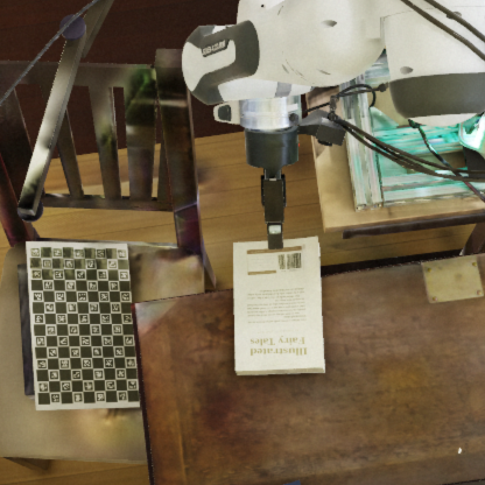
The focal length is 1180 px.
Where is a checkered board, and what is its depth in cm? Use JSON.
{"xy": [92, 289], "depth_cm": 203.5}
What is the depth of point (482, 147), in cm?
172.5
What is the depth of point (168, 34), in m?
2.67
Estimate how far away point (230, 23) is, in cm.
266.4
